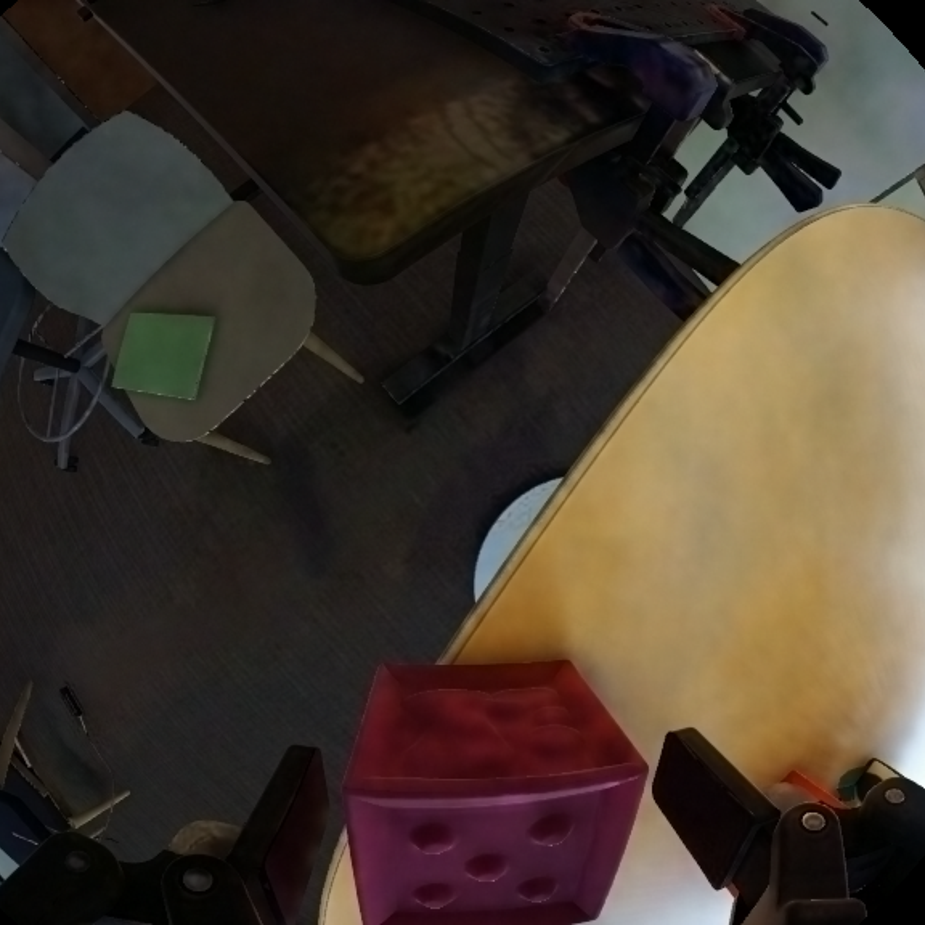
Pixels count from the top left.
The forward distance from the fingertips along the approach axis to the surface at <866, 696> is 2.5 centimetres.
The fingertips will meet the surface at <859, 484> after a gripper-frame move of 15.4 centimetres right, 6.4 centimetres up and 2.6 centimetres forward.
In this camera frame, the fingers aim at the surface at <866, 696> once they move down.
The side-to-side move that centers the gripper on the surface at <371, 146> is 4.3 centimetres left.
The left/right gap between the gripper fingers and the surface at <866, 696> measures 18.9 centimetres right.
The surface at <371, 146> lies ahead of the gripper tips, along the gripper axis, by 5.8 centimetres.
